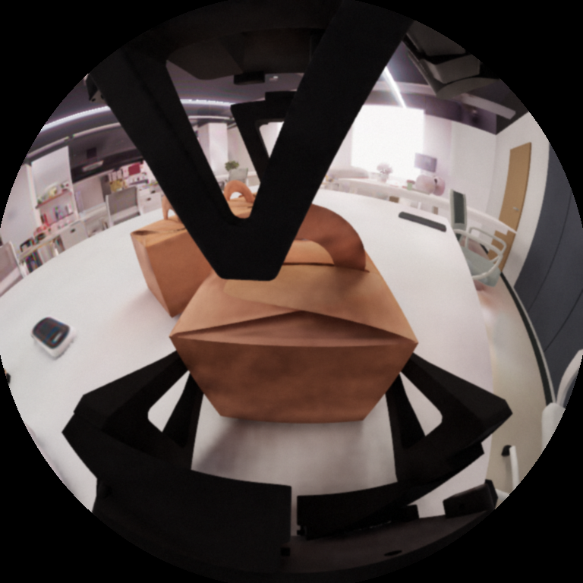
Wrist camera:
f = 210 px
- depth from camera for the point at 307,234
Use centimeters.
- Maybe 9.1 centimeters.
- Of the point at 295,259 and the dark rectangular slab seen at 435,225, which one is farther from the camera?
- The dark rectangular slab seen at 435,225, by depth.
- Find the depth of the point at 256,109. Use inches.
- 3.5 inches, roughly.
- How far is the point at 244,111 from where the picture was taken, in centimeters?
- Roughly 8.9 centimeters.
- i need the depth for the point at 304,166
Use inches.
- Approximately 1.2 inches.
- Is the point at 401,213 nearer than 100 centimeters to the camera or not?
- yep
